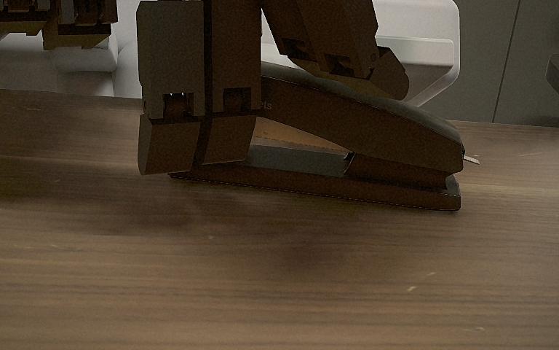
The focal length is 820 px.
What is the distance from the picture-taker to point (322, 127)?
1.368 feet

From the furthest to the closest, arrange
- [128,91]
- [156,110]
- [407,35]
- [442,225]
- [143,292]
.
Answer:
1. [407,35]
2. [128,91]
3. [442,225]
4. [156,110]
5. [143,292]

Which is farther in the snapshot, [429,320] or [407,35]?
[407,35]

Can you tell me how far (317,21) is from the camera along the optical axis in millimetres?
351

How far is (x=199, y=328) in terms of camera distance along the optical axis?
0.312m

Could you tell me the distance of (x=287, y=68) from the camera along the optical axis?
1.407 ft

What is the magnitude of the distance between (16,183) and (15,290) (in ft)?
0.326

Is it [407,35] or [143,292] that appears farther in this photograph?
[407,35]

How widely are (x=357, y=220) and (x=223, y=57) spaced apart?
10.7 cm

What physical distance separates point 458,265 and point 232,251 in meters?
0.105

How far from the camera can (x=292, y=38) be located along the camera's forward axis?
37.9 cm

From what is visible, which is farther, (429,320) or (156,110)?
(156,110)

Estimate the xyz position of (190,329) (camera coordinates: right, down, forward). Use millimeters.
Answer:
(-34, 59, 311)

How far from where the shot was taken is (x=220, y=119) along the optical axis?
1.252ft

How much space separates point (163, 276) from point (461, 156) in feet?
0.551

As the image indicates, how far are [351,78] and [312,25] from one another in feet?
0.104

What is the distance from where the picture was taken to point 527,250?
15.73 inches

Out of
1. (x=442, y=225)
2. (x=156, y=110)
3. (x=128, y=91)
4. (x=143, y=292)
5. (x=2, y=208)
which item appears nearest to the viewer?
(x=143, y=292)

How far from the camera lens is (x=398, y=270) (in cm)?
36.9

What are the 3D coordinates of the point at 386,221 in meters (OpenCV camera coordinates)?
(0.054, 0.023, 0.413)

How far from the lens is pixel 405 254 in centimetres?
38.3

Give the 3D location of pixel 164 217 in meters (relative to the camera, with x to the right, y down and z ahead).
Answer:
(-0.055, 0.020, 0.392)

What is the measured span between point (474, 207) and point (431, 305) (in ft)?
0.358
